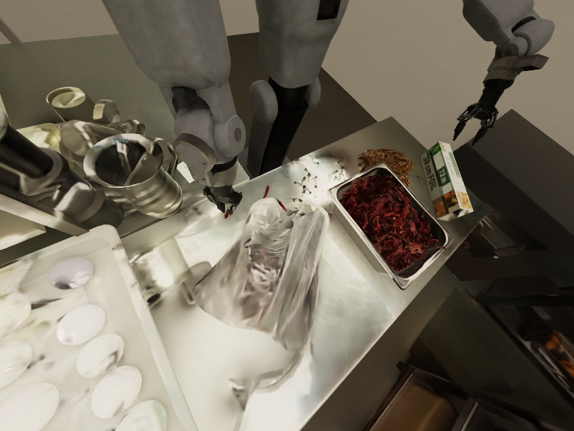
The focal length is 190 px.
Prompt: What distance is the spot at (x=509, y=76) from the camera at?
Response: 22.9 in

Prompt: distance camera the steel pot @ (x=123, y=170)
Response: 17.2 in

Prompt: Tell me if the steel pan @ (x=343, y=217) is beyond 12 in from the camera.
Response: Yes

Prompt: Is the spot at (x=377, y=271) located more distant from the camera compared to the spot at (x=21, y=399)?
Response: Yes

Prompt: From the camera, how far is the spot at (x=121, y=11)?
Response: 7.0 in

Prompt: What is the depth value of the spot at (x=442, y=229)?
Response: 22.7 in

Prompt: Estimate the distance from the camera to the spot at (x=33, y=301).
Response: 16.1 in

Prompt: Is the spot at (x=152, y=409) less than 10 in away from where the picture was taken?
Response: No

